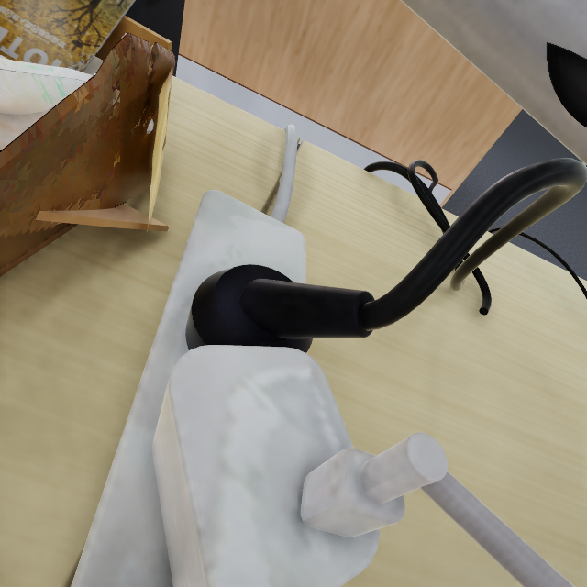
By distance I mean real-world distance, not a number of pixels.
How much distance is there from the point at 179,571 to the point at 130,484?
0.95 inches

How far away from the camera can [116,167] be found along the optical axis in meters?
0.135

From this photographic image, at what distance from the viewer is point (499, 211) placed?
0.077 m

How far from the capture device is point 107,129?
0.387ft

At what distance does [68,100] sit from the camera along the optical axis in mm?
95

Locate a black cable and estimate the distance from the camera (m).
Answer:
[418, 161], 0.283 m

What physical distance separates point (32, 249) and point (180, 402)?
4.69 inches

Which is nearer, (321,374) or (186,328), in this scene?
(321,374)

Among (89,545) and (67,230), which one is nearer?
(89,545)

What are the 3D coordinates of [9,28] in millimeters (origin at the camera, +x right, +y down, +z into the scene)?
(-115, -107, 148)

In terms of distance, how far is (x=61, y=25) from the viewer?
150 mm

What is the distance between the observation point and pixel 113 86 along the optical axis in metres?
0.111

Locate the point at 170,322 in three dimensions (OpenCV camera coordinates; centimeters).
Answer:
(-3.8, 0.9, 11.2)

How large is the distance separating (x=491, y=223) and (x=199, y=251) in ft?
0.316

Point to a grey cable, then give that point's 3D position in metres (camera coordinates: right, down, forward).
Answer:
[289,157], at (-0.003, -0.085, 0.228)

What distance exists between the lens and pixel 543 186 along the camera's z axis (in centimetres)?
8.2

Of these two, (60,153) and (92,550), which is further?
(60,153)

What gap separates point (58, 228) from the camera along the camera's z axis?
0.492 ft

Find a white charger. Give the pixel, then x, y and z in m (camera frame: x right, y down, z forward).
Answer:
[317,520], at (0.003, 0.032, 0.052)

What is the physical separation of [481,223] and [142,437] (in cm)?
9.2
